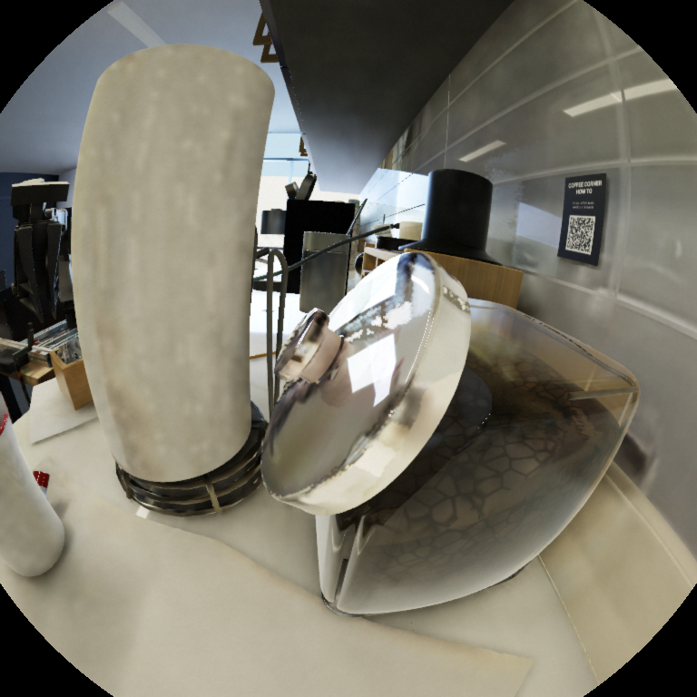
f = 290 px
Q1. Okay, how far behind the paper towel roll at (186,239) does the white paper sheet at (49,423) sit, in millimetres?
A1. Around 82 mm.

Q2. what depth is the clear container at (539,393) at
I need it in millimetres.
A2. Around 69 mm.

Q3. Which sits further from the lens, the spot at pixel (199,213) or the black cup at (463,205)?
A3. The black cup at (463,205).

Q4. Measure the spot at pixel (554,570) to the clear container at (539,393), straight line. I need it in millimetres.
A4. Around 196 mm.

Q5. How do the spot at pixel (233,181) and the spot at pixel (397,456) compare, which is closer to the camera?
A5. The spot at pixel (397,456).

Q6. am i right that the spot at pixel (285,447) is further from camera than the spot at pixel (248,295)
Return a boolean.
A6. False

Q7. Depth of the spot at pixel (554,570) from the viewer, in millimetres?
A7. Around 133 mm.

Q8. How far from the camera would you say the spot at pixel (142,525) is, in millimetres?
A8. Around 154 mm.

